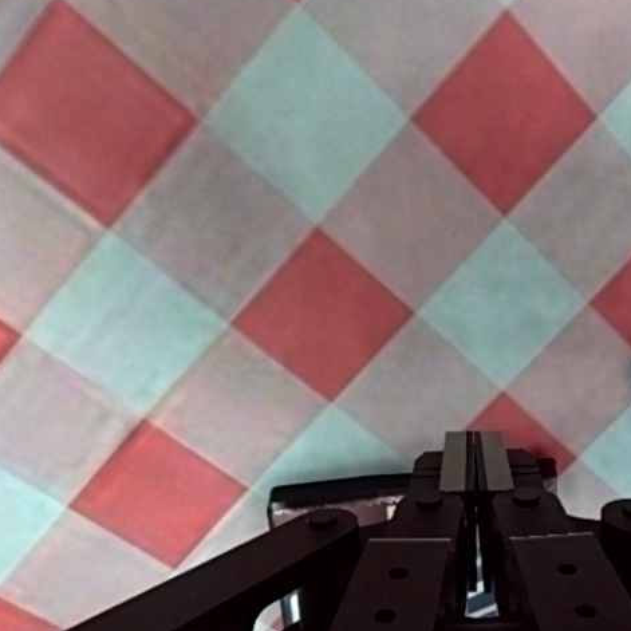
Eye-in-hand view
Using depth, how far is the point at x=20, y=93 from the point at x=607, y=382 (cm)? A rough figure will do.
About 19 centimetres.
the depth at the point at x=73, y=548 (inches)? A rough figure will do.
About 9 inches.
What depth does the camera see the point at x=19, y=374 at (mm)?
About 209 millimetres.
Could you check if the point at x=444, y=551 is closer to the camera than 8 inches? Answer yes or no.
Yes.
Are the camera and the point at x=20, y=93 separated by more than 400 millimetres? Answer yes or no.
No.
